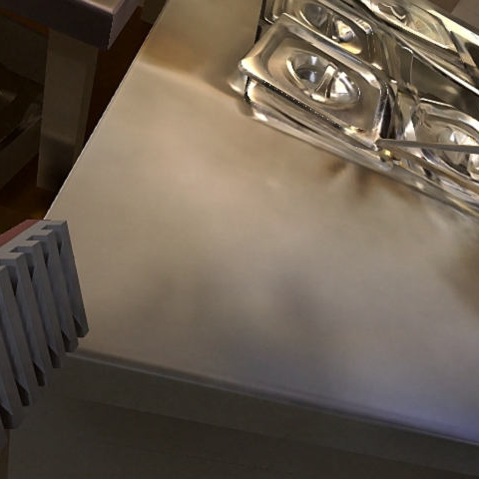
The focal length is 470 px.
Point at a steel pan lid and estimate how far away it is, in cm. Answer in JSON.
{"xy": [267, 54], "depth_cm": 46.2}
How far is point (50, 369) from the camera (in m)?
0.07
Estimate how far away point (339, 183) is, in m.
0.40
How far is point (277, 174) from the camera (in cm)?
36.7
